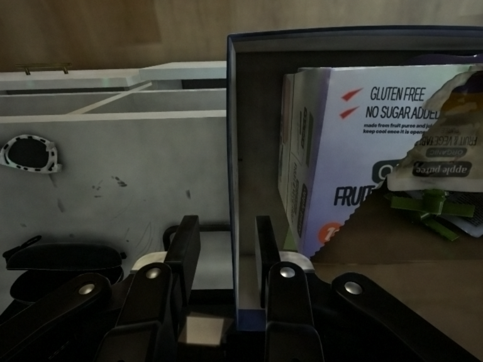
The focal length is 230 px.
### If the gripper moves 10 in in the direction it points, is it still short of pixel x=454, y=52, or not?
No.

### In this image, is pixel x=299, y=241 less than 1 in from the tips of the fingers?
No.

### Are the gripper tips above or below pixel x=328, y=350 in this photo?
Above.

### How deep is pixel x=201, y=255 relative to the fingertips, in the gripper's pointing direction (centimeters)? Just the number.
20.5

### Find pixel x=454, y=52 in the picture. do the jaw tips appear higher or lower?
Lower.

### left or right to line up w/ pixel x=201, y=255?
left

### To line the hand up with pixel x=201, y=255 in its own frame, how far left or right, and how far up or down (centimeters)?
left 5.9, down 17.8

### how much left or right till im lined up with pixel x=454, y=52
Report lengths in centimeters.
right 18.1

